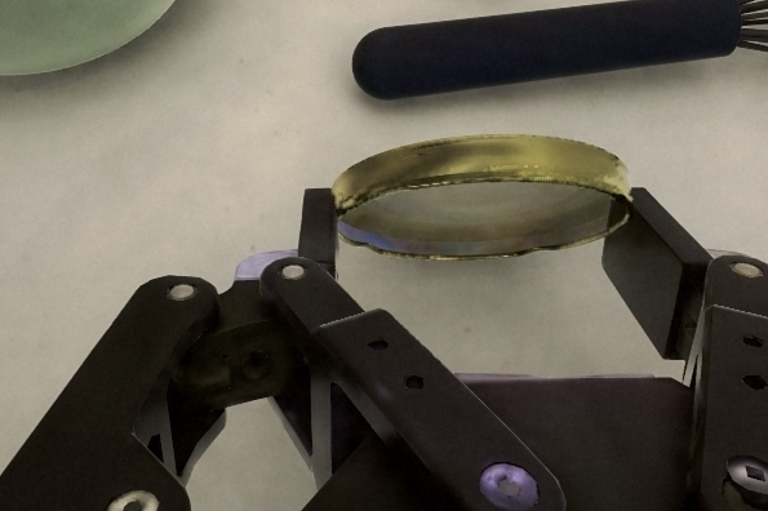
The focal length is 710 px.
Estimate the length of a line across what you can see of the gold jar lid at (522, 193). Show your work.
Real size: about 5.9 cm
Opposite edges: (335, 209), (631, 185)
Size in pixels = sqrt((631 - 335)^2 + (209 - 185)^2) = 297 px
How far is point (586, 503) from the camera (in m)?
0.078
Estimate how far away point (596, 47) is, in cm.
22.1
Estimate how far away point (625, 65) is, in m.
0.227
